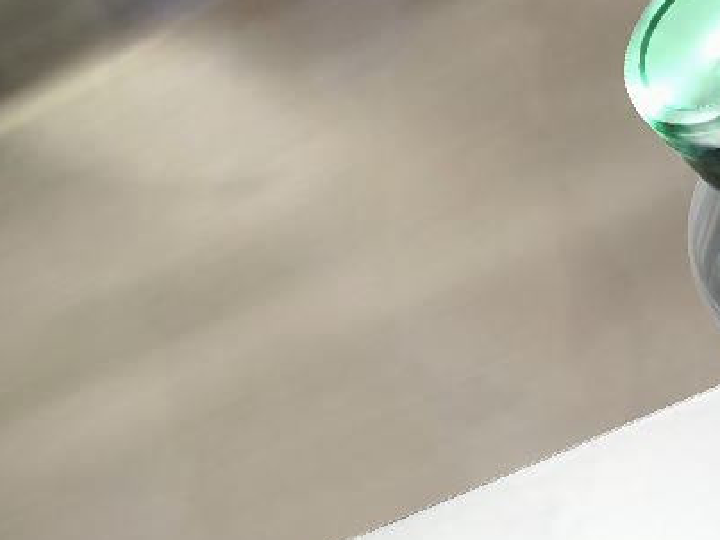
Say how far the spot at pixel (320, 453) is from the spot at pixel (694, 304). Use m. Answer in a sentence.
Measured point to point, the spot at pixel (320, 453) and the spot at pixel (694, 304) are 0.33 m apart.

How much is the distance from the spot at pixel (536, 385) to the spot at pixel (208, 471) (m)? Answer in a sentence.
In the real scene, the spot at pixel (536, 385) and the spot at pixel (208, 471) are separated by 0.31 m, point to point.

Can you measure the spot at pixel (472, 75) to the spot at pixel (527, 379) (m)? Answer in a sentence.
In the real scene, the spot at pixel (472, 75) and the spot at pixel (527, 379) are separated by 0.32 m, point to point.

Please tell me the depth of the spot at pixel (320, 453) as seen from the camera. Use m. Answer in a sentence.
The spot at pixel (320, 453) has a depth from the camera of 2.13 m.

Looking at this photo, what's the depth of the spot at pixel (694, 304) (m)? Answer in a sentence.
The depth at the spot at pixel (694, 304) is 1.97 m.

